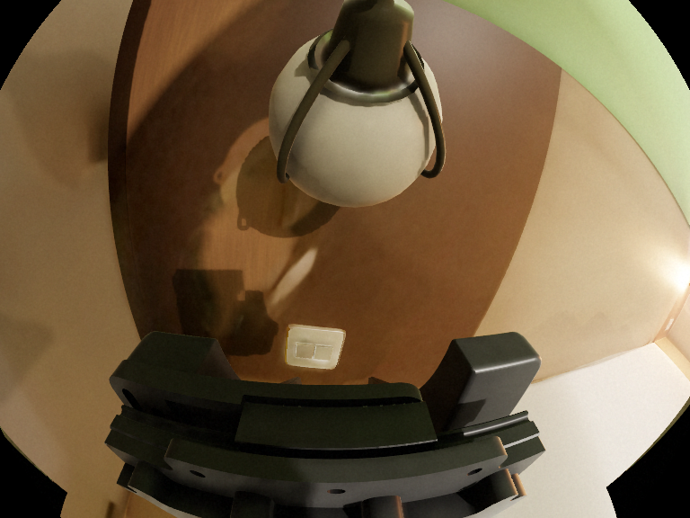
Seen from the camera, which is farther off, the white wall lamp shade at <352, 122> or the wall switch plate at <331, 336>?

The wall switch plate

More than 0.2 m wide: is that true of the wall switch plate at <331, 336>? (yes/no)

No

